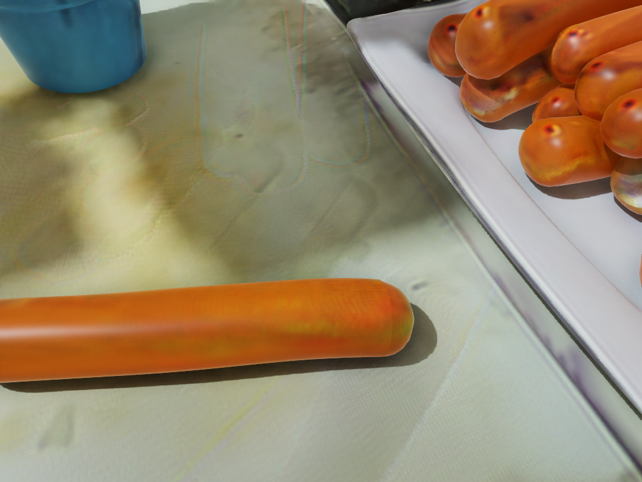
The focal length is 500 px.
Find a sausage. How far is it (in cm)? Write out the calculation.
Location: (565, 157)
Edges: (564, 116), (574, 183)
Apparent span = √((574 - 564)² + (183 - 116)²) = 68 px
True span ≈ 2.6 cm
Depth = focal length × true span / apparent span = 500 × 2.6 / 68 = 19.1 cm
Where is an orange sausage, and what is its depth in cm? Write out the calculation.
Location: (85, 335)
Edges: (202, 286), (208, 368)
Apparent span = √((208 - 202)² + (368 - 286)²) = 82 px
True span ≈ 2.3 cm
Depth = focal length × true span / apparent span = 500 × 2.3 / 82 = 14.0 cm
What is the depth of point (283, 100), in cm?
22.0
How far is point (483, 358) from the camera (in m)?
0.154
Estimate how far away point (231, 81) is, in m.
0.225
